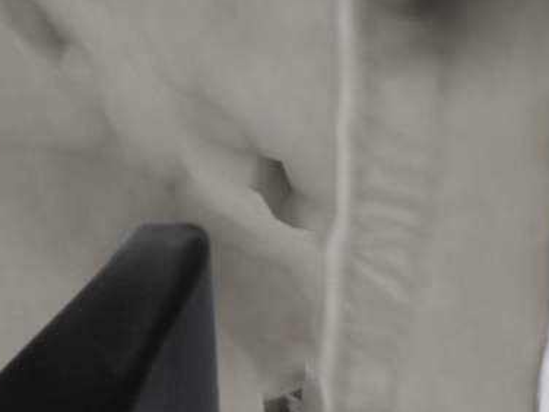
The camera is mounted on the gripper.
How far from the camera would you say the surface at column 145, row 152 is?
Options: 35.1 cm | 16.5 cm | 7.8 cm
16.5 cm

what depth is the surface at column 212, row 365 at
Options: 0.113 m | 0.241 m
0.113 m

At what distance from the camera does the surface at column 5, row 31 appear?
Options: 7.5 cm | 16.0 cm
16.0 cm

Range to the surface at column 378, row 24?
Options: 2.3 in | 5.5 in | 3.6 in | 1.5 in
5.5 in

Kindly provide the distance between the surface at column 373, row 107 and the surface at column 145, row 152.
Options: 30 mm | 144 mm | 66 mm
30 mm

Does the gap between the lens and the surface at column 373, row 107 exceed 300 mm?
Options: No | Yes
No

